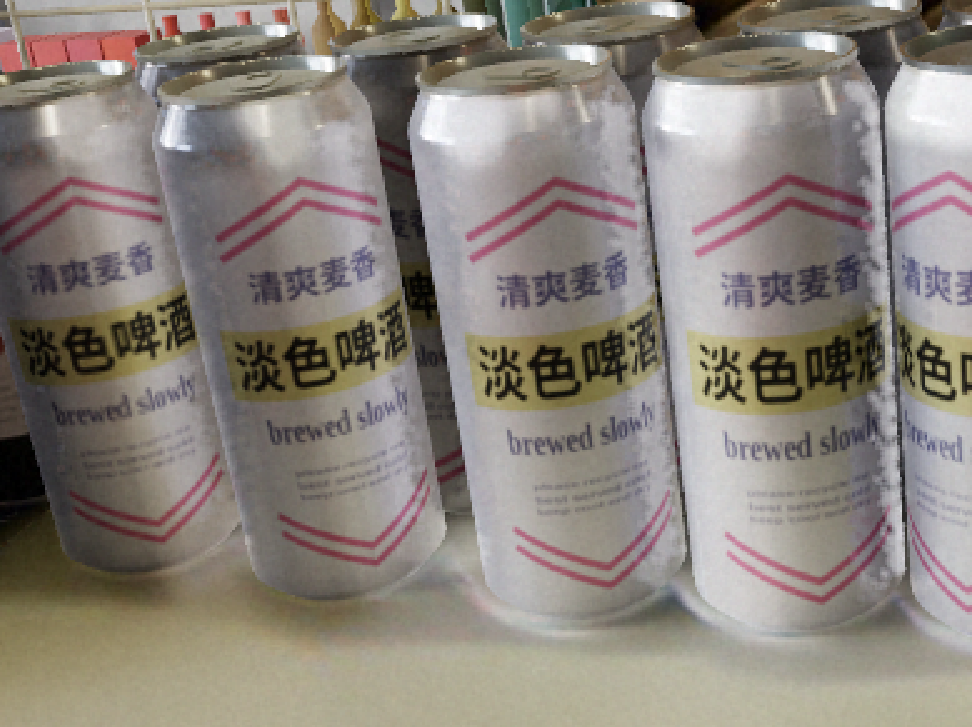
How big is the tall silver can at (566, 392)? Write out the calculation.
True span ≈ 16.7 cm
Edge pixels: (509, 47), (604, 617)
Apparent span = √((604 − 509)² + (617 − 47)²) = 578 px
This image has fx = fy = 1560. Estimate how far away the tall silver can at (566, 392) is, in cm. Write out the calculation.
Distance = focal length × true span / apparent span = 1560 × 16.7 / 578 = 45.1 cm
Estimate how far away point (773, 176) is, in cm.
38.8
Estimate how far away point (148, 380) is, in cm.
49.3
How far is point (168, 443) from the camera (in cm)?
50.2
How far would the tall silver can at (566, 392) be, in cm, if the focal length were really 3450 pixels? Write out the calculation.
Distance = focal length × true span / apparent span = 3450 × 16.7 / 578 = 99.7 cm
